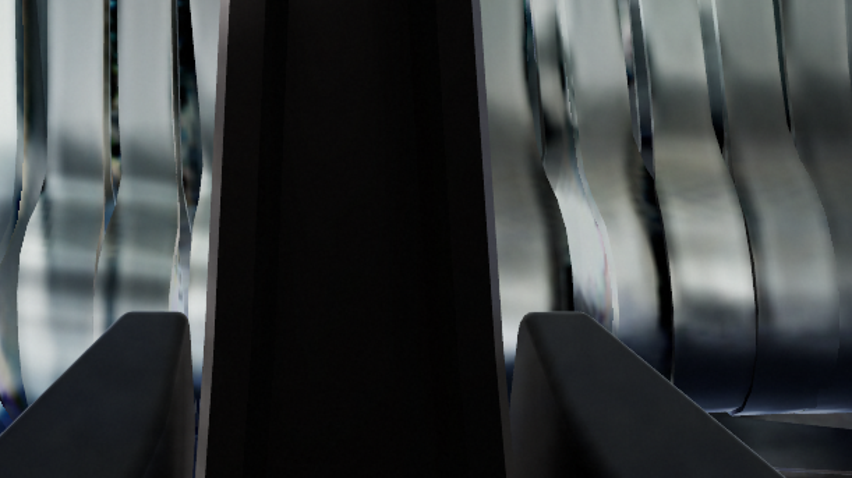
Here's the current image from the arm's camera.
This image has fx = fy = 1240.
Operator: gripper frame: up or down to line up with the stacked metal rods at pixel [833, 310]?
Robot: Down.
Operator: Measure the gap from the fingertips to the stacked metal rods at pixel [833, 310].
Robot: 19.9 cm.
